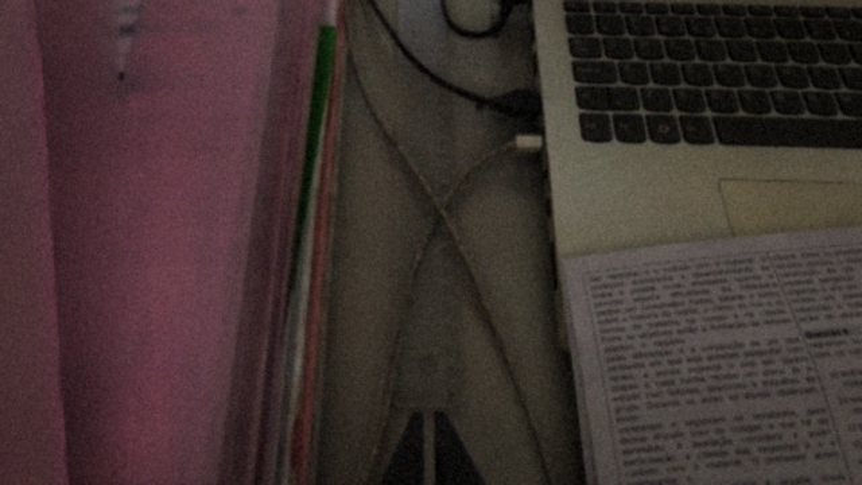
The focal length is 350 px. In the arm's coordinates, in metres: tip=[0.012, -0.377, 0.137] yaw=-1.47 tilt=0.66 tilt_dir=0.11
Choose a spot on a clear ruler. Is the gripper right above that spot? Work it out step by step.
Clear ruler: pixel (438, 360)
Spot straight below the gripper: (428, 404)
Error right in the image ≈ 0.005 m
Error up in the image ≈ 0.020 m
Image right, in the arm's axes = (cos(yaw), sin(yaw)) = (cos(-1.47), sin(-1.47)) = (0.101, -0.995)
Image up, in the arm's axes = (-sin(yaw), cos(yaw)) = (0.995, 0.101)
Move = error right × image right + error up × image up = 0.005 × (0.101, -0.995) + 0.020 × (0.995, 0.101) = (0.020, -0.003) m
Target = tip + move = (0.012, -0.377) + (0.020, -0.003) = (0.032, -0.380) m
Distance to move = √(0.020² + (-0.003)²) = 0.02022 m
Lined up (within 0.02 m)? 0.02022 ≥ 0.02, so no
